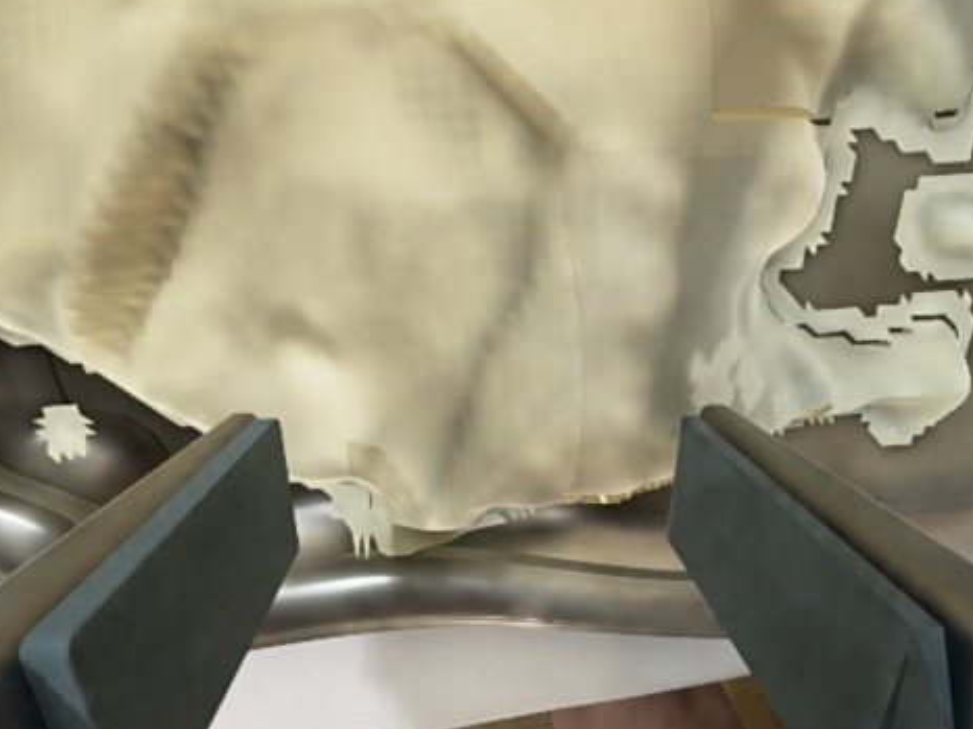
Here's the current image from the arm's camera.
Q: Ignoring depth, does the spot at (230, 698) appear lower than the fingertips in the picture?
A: Yes
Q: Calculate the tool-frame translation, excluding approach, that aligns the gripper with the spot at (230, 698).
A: Left 3.1 inches, down 4.2 inches
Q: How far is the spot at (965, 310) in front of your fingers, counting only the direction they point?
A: 2.1 inches
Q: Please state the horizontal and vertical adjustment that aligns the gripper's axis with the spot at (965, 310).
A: Right 4.6 inches, up 0.6 inches
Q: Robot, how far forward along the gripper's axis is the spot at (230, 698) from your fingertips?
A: 2.4 inches
